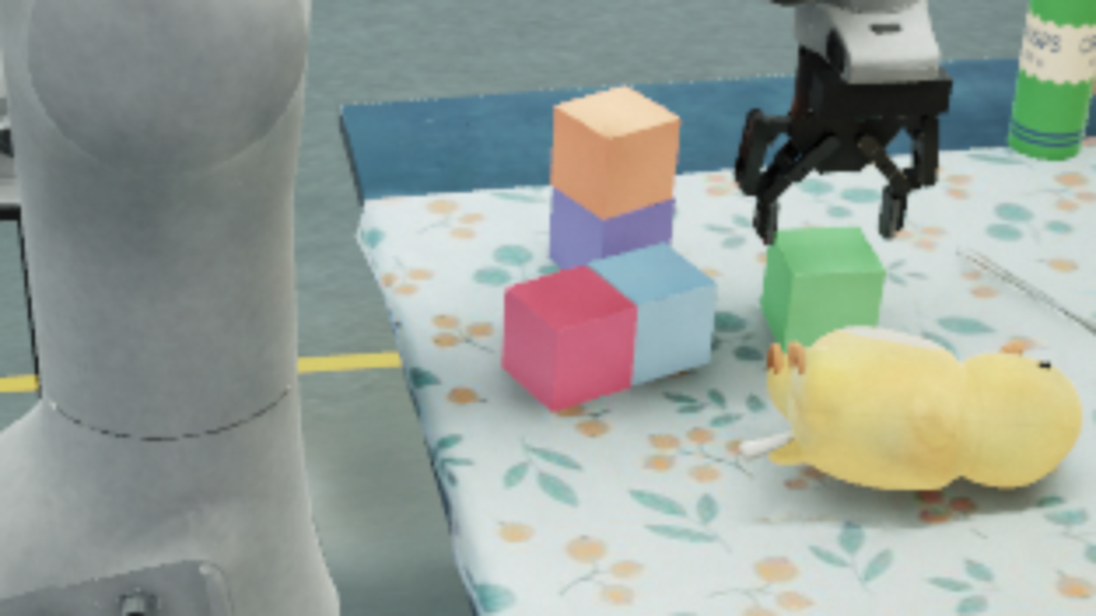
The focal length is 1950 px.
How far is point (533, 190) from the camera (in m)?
1.709
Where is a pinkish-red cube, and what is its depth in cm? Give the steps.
Pixel: (593, 358)
Edges: (569, 270), (569, 405)
Span in the image = 405 - 270 = 135 px
Actual span ≈ 10.2 cm
Distance from the camera = focal length * actual span / span in the image = 1950 * 10.2 / 135 = 147.3 cm
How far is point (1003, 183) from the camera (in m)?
1.723
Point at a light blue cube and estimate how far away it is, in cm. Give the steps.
Pixel: (674, 295)
Edges: (644, 248), (680, 370)
Span in the image = sqrt((680 - 644)^2 + (370 - 248)^2) = 127 px
Actual span ≈ 9.7 cm
Distance from the camera = focal length * actual span / span in the image = 1950 * 9.7 / 127 = 148.9 cm
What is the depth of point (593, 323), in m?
1.394
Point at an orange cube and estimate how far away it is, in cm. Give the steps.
Pixel: (618, 124)
Edges: (553, 150), (675, 156)
Span in the image = sqrt((675 - 553)^2 + (156 - 150)^2) = 122 px
Actual span ≈ 9.5 cm
Distance from the camera = focal length * actual span / span in the image = 1950 * 9.5 / 122 = 151.8 cm
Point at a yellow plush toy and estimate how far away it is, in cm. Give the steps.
Pixel: (877, 390)
Edges: (770, 398), (1081, 426)
Span in the image = sqrt((1081 - 770)^2 + (426 - 398)^2) = 312 px
Actual span ≈ 20.6 cm
Distance from the camera = focal length * actual span / span in the image = 1950 * 20.6 / 312 = 128.8 cm
